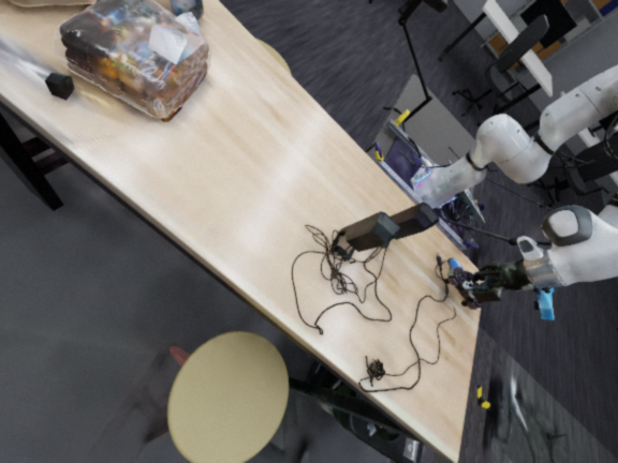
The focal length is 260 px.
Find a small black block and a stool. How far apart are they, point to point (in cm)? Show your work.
Small black block: at (55, 81), depth ≈ 44.8 cm
Stool: at (221, 376), depth ≈ 73.5 cm
Difference in the image plane ≈ 68.8 cm
Depth difference = 73.5 - 44.8 = 28.7 cm
Total distance = √(difference in the image plane² + depth difference²) = √(68.8² + 28.7²) = 74.5 cm
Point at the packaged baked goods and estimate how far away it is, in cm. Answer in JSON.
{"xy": [141, 75], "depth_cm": 47.1}
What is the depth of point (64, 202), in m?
1.224
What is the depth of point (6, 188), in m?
1.141
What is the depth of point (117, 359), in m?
1.137
